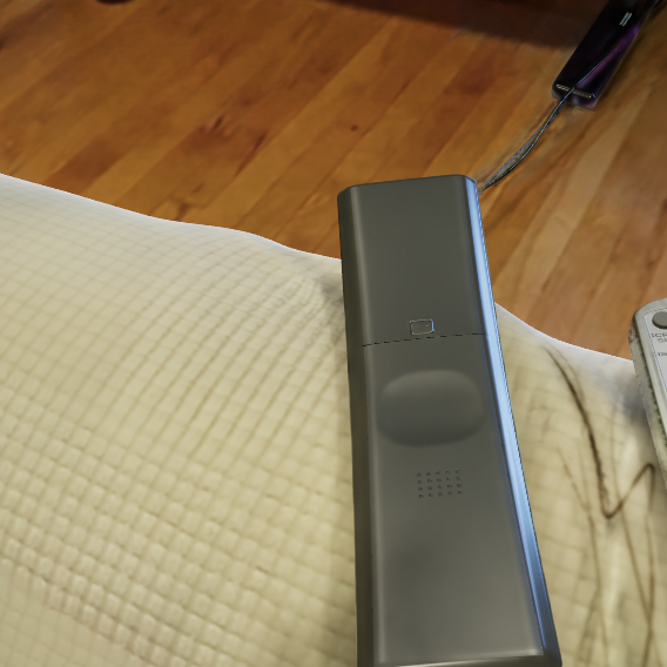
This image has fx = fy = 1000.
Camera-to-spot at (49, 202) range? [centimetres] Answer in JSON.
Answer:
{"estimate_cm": 41.5}
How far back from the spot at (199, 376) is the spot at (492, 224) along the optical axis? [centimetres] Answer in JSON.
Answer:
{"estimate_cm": 115.9}
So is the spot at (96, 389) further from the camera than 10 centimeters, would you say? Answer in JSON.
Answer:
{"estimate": true}
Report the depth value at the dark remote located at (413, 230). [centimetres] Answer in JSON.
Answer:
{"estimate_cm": 33.3}
